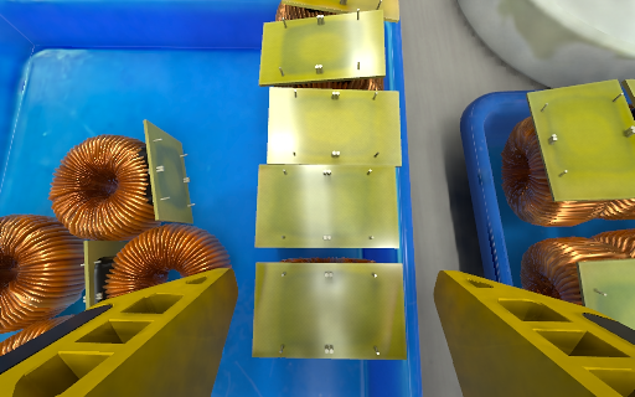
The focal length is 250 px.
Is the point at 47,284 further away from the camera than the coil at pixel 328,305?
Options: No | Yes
Yes
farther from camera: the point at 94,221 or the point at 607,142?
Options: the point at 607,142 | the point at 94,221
the point at 94,221
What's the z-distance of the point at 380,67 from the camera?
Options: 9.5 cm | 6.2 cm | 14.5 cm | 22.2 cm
9.5 cm
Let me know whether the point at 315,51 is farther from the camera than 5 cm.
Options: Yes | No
Yes
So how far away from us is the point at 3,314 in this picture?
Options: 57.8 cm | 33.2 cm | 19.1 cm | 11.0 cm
11.0 cm
